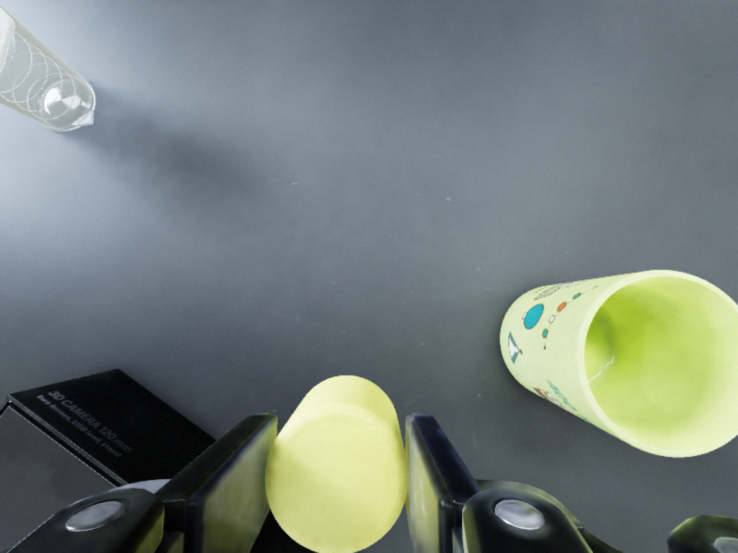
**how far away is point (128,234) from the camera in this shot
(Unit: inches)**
10.1 inches.

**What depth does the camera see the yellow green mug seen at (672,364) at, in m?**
0.190 meters.

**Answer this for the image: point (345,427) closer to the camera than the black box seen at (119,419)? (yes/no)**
Yes.

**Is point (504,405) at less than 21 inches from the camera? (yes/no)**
Yes.

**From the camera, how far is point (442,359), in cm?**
24.6 centimeters.

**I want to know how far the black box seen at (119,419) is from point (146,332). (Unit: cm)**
6.7 centimeters.

